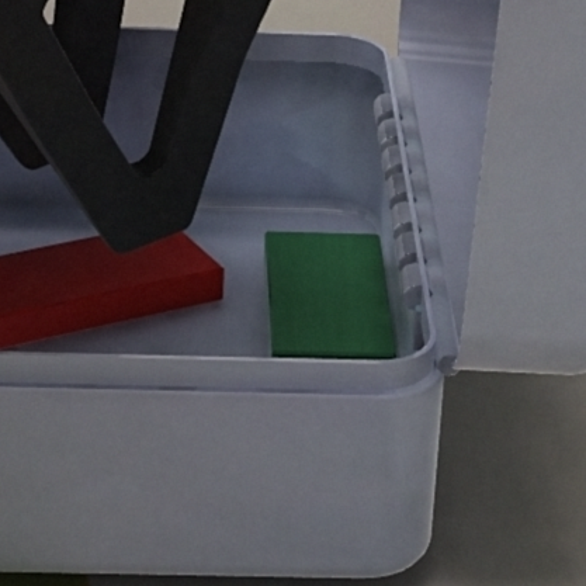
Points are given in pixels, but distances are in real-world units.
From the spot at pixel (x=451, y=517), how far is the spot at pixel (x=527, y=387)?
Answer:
About 4.5 cm
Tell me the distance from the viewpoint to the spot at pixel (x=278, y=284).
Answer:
About 48.4 cm
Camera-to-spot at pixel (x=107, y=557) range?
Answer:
About 41.3 cm
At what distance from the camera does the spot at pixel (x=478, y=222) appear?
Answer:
About 38.9 cm
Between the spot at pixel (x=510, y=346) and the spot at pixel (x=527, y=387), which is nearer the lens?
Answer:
The spot at pixel (x=510, y=346)
